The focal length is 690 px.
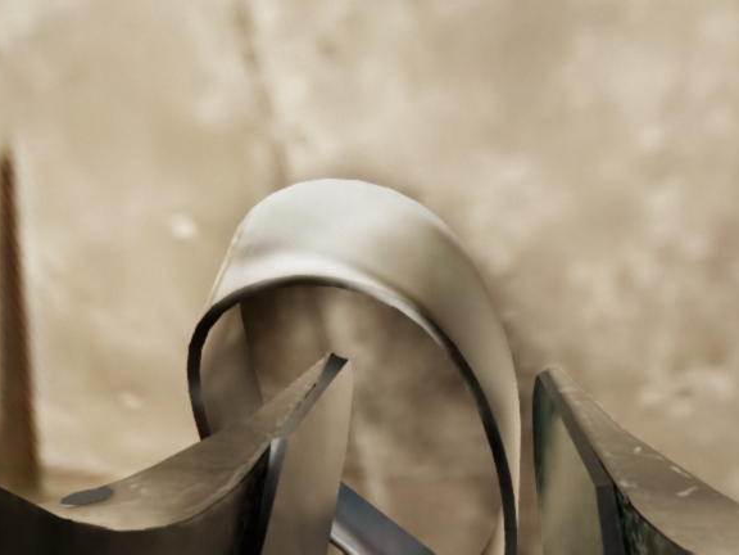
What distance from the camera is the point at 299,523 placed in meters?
0.11

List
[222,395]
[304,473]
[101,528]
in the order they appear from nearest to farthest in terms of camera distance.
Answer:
[101,528]
[304,473]
[222,395]

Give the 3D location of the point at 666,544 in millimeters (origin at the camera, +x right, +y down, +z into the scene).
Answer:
(29, 26, 65)

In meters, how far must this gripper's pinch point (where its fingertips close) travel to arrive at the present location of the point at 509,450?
0.02

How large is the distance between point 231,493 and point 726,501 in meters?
0.06

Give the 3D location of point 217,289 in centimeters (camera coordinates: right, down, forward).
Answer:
(-2.9, 0.2, 13.6)

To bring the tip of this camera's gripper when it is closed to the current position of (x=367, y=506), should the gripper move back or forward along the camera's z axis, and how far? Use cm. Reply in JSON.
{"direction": "forward", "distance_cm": 1.8}

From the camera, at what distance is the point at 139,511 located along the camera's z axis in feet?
0.23

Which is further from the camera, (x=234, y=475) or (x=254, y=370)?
(x=254, y=370)

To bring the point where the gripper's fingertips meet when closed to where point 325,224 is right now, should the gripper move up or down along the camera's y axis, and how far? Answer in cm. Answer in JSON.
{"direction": "up", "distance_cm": 2.7}

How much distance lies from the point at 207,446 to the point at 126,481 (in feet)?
0.05

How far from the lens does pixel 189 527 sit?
0.07m

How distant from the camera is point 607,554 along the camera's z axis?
0.08 meters

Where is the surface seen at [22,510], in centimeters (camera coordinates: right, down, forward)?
(-2.0, 1.4, 4.2)

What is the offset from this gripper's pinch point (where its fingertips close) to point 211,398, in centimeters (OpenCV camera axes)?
(-4.8, 0.9, 0.8)

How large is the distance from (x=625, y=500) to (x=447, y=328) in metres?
0.05

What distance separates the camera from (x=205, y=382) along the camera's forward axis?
14.7cm

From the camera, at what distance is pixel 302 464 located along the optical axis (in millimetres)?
104

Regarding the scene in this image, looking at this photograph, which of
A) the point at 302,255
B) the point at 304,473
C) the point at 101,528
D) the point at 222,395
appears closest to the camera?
the point at 101,528

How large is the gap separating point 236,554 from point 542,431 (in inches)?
2.74

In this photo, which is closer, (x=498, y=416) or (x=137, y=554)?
(x=137, y=554)

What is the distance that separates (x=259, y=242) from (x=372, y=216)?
0.02 m

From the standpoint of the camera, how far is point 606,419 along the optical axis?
0.11 meters

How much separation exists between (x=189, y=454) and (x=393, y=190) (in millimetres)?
74

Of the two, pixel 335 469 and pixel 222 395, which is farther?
pixel 222 395

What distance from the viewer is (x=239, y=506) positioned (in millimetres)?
84

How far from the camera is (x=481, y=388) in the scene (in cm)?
13.1
